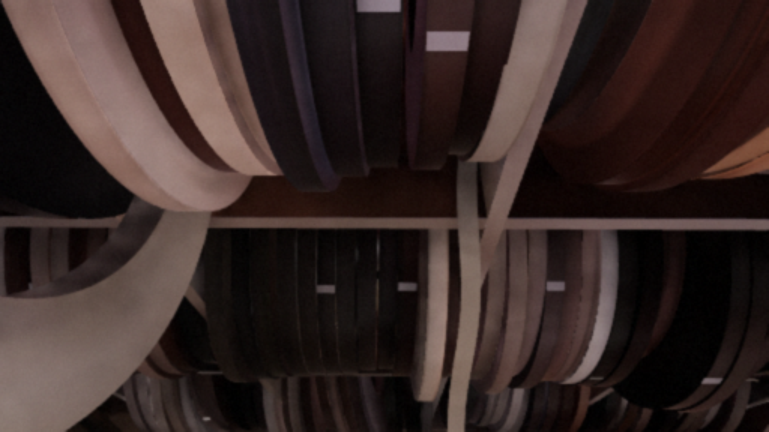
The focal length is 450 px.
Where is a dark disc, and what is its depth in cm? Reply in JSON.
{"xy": [675, 252], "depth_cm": 58.6}
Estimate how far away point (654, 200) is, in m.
0.42
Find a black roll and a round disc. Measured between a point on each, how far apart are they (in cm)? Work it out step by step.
Black roll: at (382, 33), depth ≈ 21.5 cm
Round disc: at (96, 75), depth ≈ 20.1 cm
Difference in the image plane ≈ 13.1 cm
Depth difference = 21.5 - 20.1 = 1.4 cm
Straight-line distance = √(difference in the image plane² + depth difference²) = √(13.1² + 1.4²) = 13.2 cm
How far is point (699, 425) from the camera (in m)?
1.03
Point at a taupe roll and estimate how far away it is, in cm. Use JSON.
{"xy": [518, 258], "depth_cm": 54.1}
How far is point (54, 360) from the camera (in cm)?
22.7
